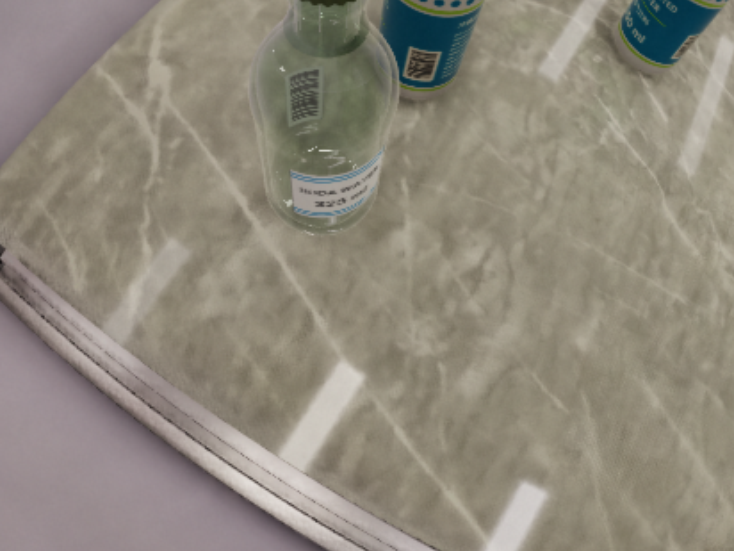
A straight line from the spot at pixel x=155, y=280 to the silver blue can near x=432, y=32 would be 19.5 centimeters long.
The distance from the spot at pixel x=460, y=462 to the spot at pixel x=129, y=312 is 19.0 centimeters.
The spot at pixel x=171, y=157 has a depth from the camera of 32.0 centimeters.
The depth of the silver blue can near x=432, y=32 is 27.7 centimeters.
